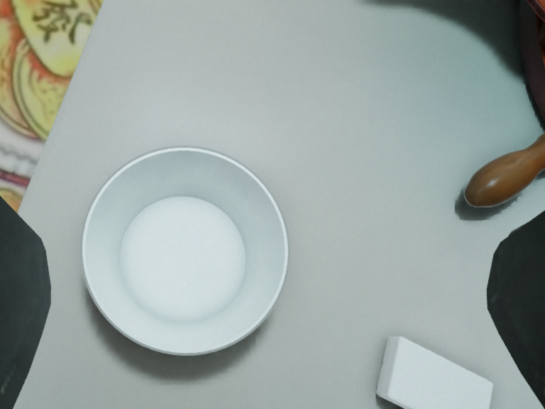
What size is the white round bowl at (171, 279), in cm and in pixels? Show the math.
Real size ≈ 12.3 cm
Edges: (185, 145), (185, 355)
Apparent size = 355 − 145 = 210 px
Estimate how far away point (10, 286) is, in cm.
7.9
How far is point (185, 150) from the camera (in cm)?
39.0
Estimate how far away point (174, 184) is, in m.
0.43
